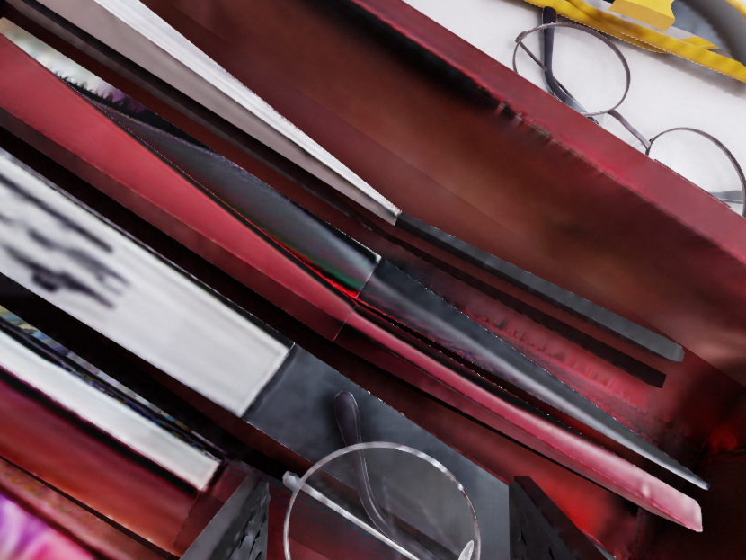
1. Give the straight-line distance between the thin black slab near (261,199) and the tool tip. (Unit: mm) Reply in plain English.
That's about 111 mm.
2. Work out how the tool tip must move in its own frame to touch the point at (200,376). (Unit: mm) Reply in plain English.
Roughly 54 mm to the left, 35 mm up and 7 mm forward.
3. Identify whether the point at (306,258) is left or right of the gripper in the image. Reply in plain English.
Pretty sure it's left.
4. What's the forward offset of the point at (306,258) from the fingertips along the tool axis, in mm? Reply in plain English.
It's 29 mm.
